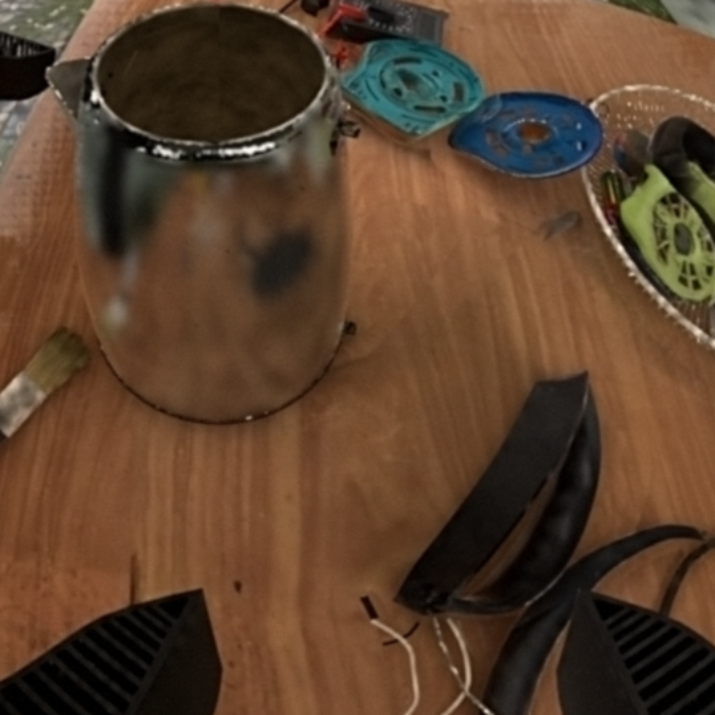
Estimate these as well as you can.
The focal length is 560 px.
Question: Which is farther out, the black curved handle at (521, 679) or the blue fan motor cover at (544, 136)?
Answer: blue fan motor cover

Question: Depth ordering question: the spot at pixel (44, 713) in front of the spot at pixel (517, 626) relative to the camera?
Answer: yes

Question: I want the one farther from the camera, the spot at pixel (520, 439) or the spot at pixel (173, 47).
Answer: spot at pixel (520, 439)

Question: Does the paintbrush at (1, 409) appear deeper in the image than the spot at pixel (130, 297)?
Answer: yes

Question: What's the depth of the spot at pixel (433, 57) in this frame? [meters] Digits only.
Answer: 0.467

